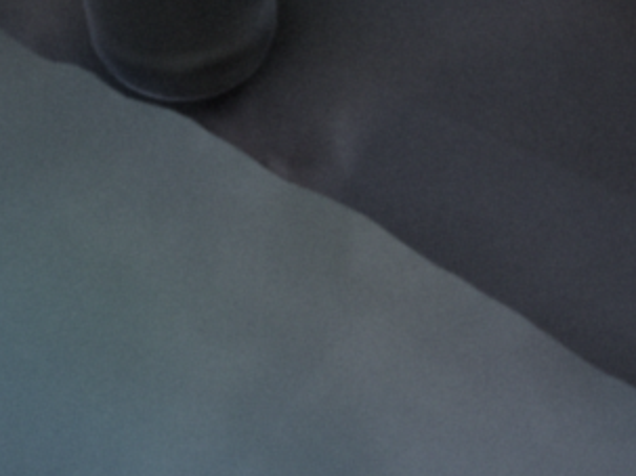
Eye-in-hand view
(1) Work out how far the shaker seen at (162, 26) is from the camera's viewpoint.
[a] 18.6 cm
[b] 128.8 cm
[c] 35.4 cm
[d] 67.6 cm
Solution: c
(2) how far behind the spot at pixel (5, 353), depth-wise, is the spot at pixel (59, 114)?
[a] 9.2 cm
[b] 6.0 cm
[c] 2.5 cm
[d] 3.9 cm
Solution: b
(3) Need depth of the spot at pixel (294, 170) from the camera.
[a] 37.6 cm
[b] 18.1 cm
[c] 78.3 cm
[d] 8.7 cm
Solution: a
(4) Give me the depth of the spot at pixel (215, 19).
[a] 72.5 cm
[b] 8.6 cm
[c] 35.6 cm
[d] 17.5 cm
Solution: c
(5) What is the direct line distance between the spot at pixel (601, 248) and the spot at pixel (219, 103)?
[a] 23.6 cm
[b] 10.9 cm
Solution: b
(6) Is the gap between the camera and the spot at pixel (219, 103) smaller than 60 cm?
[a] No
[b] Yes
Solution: b
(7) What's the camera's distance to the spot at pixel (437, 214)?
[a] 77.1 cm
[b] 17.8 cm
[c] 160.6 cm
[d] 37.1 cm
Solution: d
